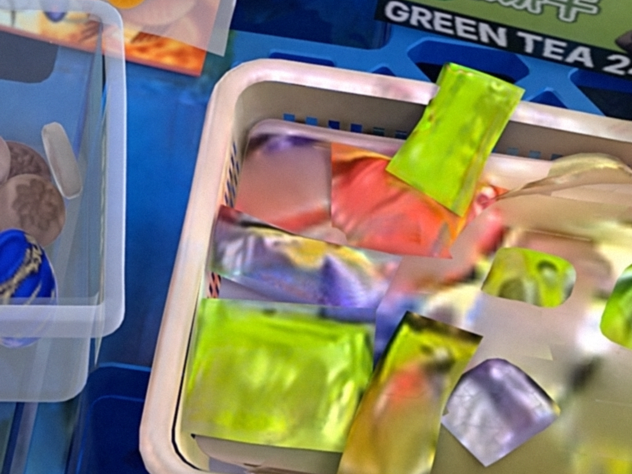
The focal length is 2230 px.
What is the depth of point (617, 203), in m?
1.182
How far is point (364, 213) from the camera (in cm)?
115.2
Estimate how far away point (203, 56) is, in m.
1.282
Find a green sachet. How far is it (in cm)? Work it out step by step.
Position in the image: (471, 125)
Edges: (422, 117), (490, 152)
Span in pixels = √((490 − 422)² + (152 − 117)²) = 76 px
Physical span ≈ 4.1 cm
Distance = focal length × physical span ÷ span in pixels = 2230 × 4.1 ÷ 76 = 120.3 cm
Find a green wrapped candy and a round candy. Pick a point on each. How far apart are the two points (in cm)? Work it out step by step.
Green wrapped candy: at (542, 275), depth ≈ 114.0 cm
Round candy: at (66, 159), depth ≈ 119.1 cm
Offset in the image plane ≈ 25.8 cm
Depth offset = 119.1 − 114.0 = 5.1 cm
Total distance = √(offset in the image plane² + depth offset²) = √(25.8² + 5.1²) = 26.3 cm
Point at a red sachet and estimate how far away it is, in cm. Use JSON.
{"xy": [404, 212], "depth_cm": 114.8}
